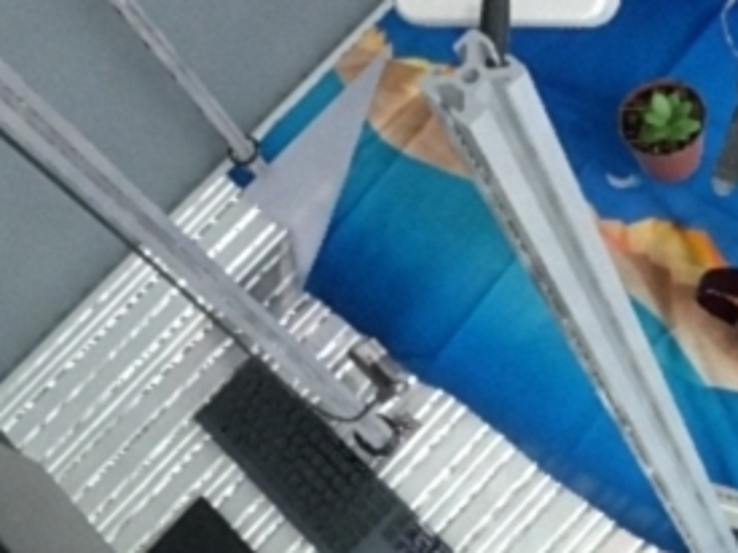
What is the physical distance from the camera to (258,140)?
190.5cm

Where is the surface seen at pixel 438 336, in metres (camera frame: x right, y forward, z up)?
(0.091, 1.693, -0.078)

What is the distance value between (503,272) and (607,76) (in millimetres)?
313

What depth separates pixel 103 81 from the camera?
1.71m

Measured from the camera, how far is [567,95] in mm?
1773

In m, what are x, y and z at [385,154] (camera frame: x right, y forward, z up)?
(0.023, 1.829, 0.169)

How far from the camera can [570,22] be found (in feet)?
1.66

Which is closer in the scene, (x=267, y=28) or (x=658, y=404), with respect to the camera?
(x=658, y=404)

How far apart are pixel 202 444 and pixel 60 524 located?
0.29 m

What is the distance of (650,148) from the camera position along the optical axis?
1.59 meters

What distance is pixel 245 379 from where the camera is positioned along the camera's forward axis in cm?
173.5

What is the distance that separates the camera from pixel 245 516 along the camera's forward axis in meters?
1.70

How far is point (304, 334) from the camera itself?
1761 mm

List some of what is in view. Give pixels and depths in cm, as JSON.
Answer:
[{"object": "plant", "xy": [666, 151], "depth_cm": 159.0}]

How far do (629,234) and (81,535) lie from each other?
75.7 cm

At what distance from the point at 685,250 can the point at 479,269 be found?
0.883ft
